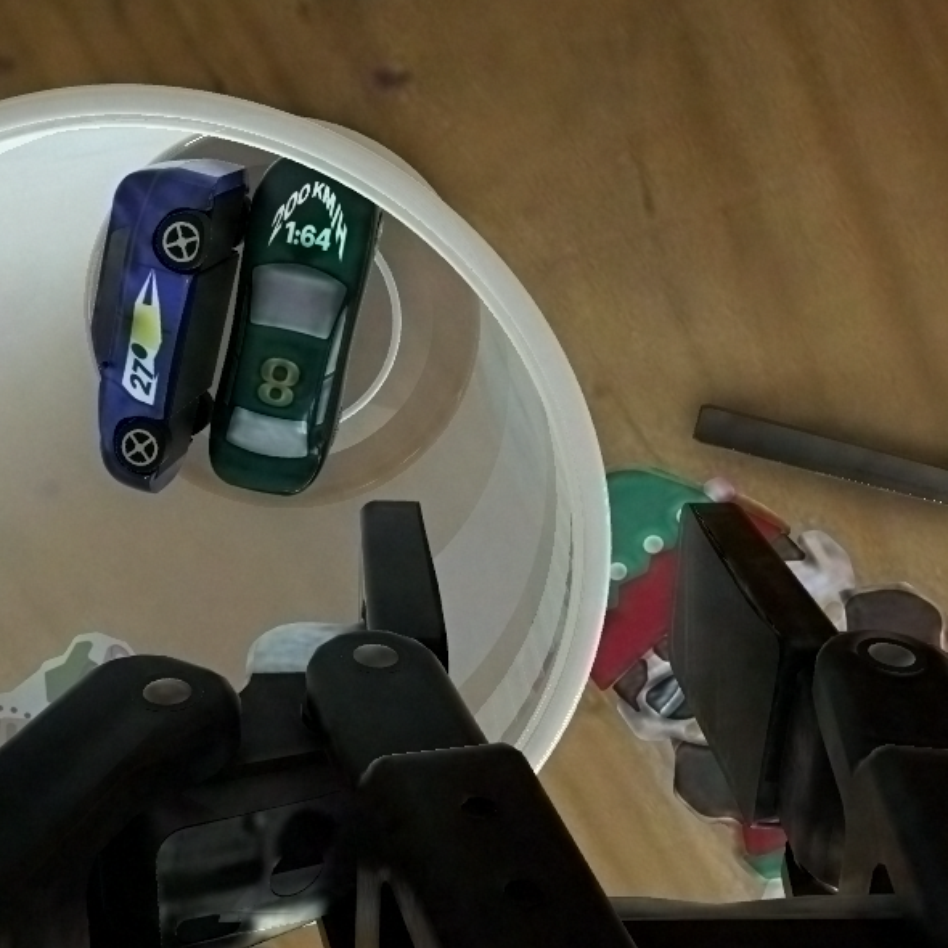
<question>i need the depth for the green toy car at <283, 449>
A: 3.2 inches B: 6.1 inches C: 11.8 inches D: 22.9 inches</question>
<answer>C</answer>
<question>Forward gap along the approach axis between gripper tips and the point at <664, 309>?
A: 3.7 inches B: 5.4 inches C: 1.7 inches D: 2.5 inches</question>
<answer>B</answer>
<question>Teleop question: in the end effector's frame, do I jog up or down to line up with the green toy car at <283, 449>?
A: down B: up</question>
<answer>A</answer>
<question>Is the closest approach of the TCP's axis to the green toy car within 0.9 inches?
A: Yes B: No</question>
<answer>B</answer>
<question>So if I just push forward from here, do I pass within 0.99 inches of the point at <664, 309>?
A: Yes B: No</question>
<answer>B</answer>
